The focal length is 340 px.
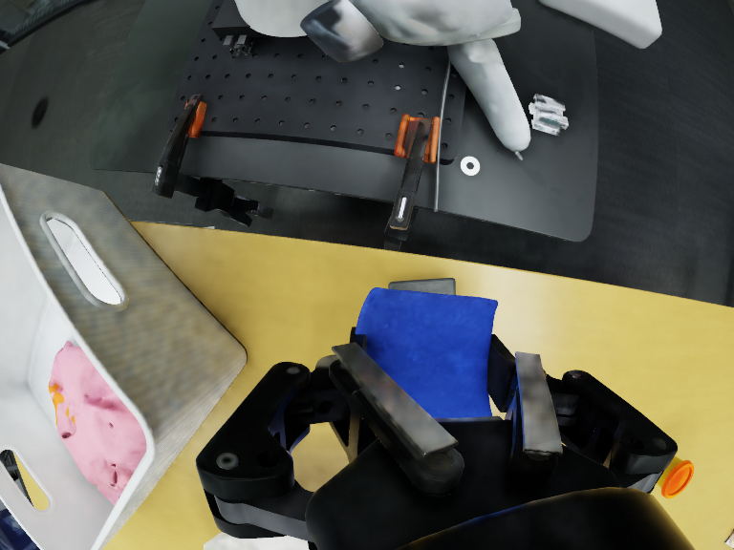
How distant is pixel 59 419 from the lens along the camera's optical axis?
0.282 meters

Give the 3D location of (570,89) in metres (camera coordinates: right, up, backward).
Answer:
(0.213, 0.195, -0.277)

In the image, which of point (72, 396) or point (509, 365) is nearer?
point (509, 365)

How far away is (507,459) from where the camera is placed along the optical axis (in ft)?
0.249

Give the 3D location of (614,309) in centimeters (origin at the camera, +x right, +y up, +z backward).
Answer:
(23.5, -3.3, -26.6)

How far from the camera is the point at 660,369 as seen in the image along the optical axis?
0.264 meters

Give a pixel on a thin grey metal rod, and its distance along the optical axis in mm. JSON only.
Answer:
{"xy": [447, 73], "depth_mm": 273}

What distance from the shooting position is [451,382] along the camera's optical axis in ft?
0.494

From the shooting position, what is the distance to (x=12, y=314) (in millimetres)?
259

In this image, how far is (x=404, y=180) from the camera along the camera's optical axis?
0.258 m

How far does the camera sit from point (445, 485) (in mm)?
63

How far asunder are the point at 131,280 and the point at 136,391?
113 mm

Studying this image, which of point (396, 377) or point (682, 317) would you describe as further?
point (682, 317)

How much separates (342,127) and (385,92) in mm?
53

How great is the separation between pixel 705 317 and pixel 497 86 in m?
0.351

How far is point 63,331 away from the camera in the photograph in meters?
0.313

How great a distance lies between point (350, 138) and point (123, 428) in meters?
0.381
